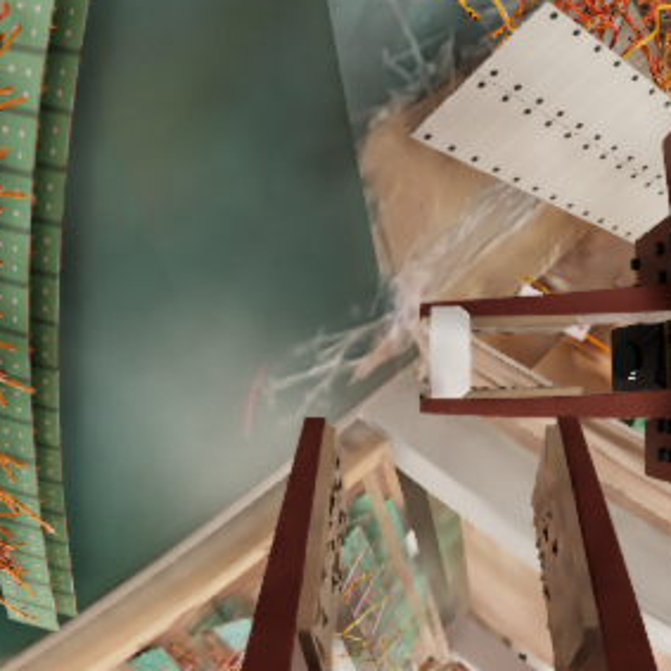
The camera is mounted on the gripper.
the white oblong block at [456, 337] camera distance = 13.1 cm
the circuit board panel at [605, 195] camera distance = 34.5 cm
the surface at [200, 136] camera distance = 23.4 cm
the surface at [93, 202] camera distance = 22.0 cm
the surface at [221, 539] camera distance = 34.8 cm
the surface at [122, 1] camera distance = 18.8 cm
